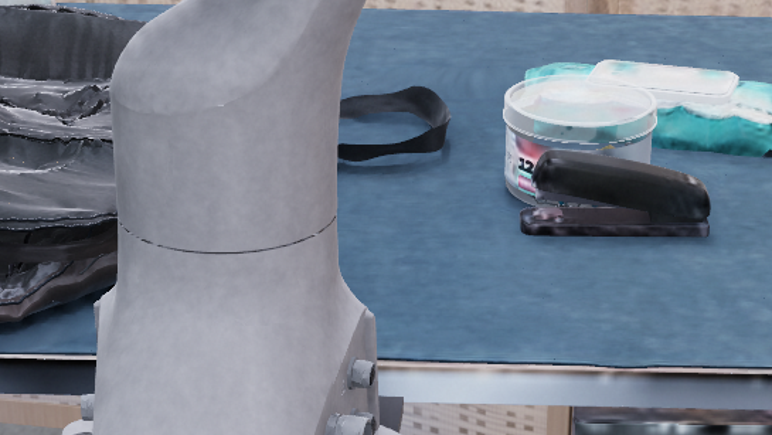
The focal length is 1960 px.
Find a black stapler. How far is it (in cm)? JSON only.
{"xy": [578, 176], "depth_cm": 131.3}
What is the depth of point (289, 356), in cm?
94.8
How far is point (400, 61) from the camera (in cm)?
166.2
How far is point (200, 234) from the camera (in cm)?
93.6
